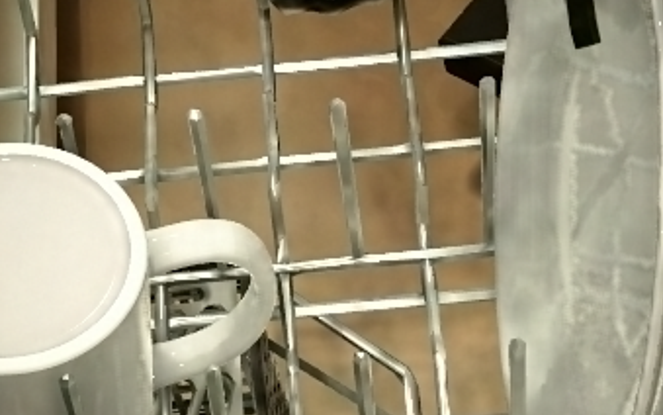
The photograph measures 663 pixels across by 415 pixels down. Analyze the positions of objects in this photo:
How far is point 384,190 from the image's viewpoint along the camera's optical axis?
1.66m

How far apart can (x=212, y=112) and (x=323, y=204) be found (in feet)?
0.33

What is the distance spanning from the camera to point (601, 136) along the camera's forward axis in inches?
32.42

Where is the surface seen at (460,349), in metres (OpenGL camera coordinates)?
(0.074, -0.081, -1.589)

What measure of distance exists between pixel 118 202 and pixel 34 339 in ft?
0.17

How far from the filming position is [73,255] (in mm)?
814

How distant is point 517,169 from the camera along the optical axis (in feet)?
2.97

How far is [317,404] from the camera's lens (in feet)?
5.17

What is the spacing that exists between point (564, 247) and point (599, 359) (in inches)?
2.26

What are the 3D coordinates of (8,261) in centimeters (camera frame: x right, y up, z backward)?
(-9.4, -1.6, -81.2)

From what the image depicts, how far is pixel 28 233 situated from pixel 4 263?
12mm

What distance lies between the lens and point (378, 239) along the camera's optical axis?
163.8 centimetres

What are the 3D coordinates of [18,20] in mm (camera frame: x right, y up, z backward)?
(-171, 102, -1516)

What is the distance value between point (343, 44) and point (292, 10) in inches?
29.22

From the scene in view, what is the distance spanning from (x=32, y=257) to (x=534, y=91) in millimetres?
180

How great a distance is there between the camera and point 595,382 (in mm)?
825

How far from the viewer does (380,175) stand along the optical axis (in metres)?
1.67

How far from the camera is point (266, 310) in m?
0.86
